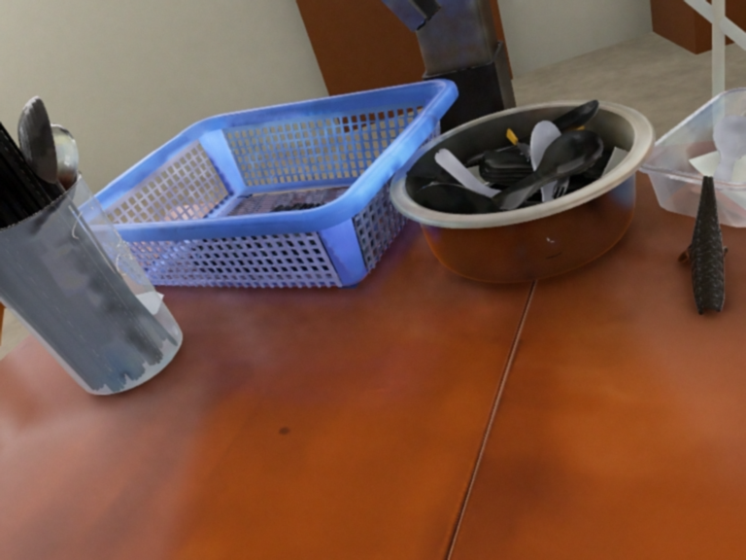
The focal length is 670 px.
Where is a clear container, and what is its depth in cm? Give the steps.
Position in the image: (91, 328)
Opposite edges: (28, 217), (137, 385)
Span in pixels = √((137 − 28)² + (385 − 217)²) = 200 px
Actual span ≈ 20.6 cm
Distance = focal length × actual span / span in pixels = 670 × 20.6 / 200 = 69.0 cm
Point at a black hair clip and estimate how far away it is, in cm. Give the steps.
Position in the image: (709, 232)
Opposite edges: (698, 310), (709, 176)
Span in pixels = √((709 − 698)² + (310 − 176)²) = 134 px
Actual span ≈ 11.2 cm
Distance = focal length × actual span / span in pixels = 670 × 11.2 / 134 = 56.0 cm
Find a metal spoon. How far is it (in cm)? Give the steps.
Position in the image: (34, 138)
Opposite edges: (27, 101), (45, 180)
Span in pixels = √((45 − 27)² + (180 − 101)²) = 81 px
Actual span ≈ 6.8 cm
Distance = focal length × actual span / span in pixels = 670 × 6.8 / 81 = 56.2 cm
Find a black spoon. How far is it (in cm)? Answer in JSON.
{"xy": [568, 151], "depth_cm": 68.9}
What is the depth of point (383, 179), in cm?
69.0
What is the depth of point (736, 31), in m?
1.276
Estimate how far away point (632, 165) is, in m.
0.597
